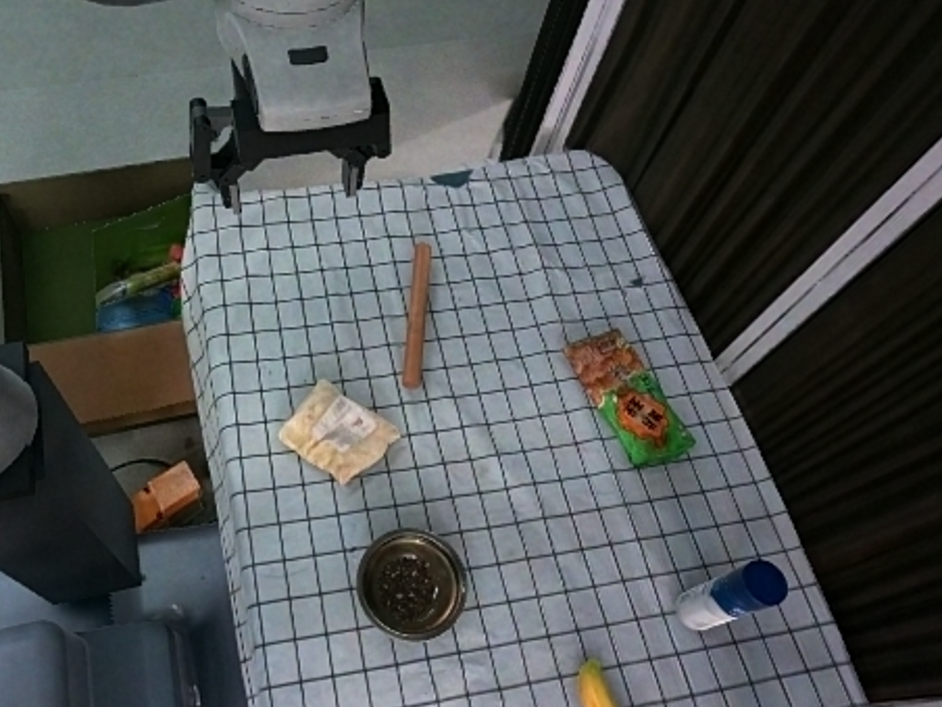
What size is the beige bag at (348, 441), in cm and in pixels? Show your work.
Actual size ≈ 12.6 cm
Endpoints: (301, 404), (375, 462)
Size in the image = √((375 - 301)² + (462 - 404)²) = 94 px
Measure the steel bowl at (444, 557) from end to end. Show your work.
Actual size ≈ 13.3 cm
Endpoints: (412, 527), (412, 642)
Size in the image = 642 - 527 = 115 px
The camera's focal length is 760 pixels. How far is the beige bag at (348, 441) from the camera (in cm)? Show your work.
Depth = focal length · actual size / size in the image = 760 · 12.6 / 94 = 101.9 cm
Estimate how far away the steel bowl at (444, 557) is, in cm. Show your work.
Depth = focal length · actual size / size in the image = 760 · 13.3 / 115 = 87.9 cm
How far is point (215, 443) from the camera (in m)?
1.080
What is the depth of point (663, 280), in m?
1.179
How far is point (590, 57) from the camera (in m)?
1.217
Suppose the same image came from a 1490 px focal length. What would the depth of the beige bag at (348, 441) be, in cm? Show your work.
Depth = focal length · actual size / size in the image = 1490 · 12.6 / 94 = 199.7 cm
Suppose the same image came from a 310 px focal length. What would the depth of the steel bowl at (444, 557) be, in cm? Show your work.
Depth = focal length · actual size / size in the image = 310 · 13.3 / 115 = 35.9 cm
